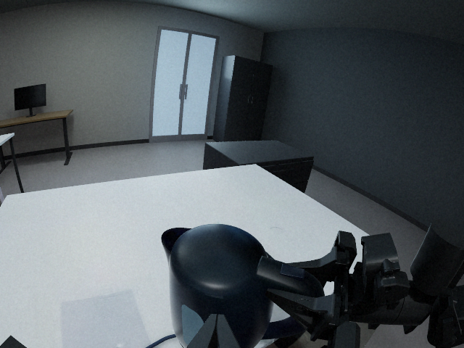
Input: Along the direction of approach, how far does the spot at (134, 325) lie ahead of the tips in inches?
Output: 5.8 inches or so.
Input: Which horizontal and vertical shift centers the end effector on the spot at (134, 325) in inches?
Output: Move 6.8 inches to the left and 8.5 inches down.
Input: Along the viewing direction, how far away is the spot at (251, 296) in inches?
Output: About 7.4 inches.
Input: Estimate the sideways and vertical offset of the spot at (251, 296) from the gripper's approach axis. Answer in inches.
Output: In gripper coordinates, pointing the fingers straight at the spot at (251, 296) calls for a shift of 1.2 inches to the right and 1.9 inches down.
